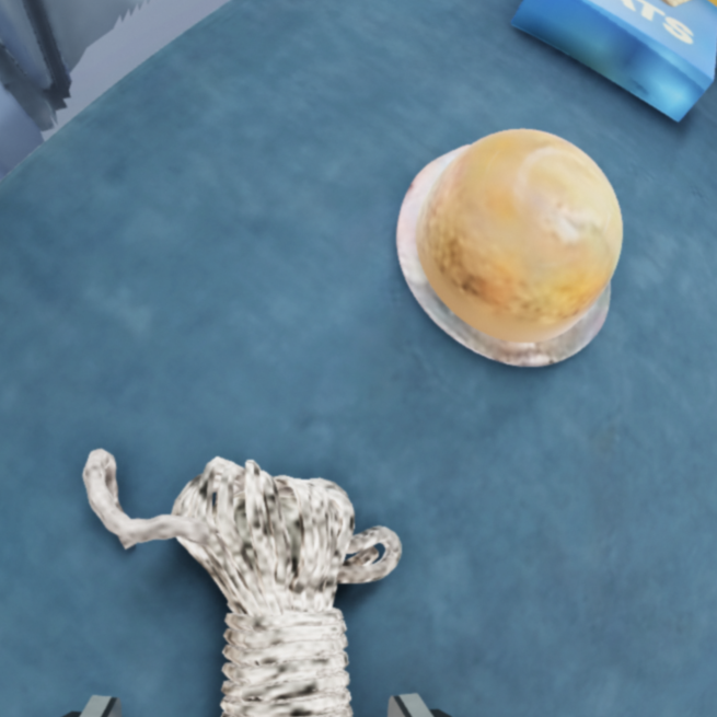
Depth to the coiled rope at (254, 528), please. 147mm
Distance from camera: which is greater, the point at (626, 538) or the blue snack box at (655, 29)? the blue snack box at (655, 29)
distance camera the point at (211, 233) 213mm
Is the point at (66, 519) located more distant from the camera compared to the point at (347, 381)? no
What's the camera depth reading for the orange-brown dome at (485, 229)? 187mm
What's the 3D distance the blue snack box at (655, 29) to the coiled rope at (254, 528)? 285mm
